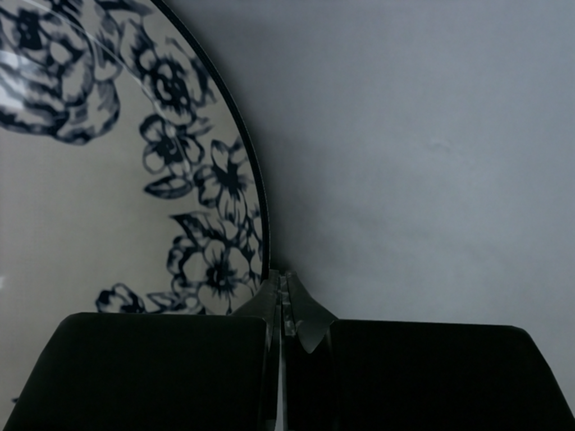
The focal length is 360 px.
Need depth of pixel (32, 177) from the camera.
A: 0.138 m
B: 0.205 m
A
How far from the camera would you say pixel (516, 212) is?
A: 0.149 m
B: 0.294 m
A
Depth to pixel (534, 323), please.
A: 0.159 m
B: 0.321 m
A
Could you work out the distance between pixel (340, 275) and pixel (475, 27)?
A: 0.197 m
B: 0.107 m
B
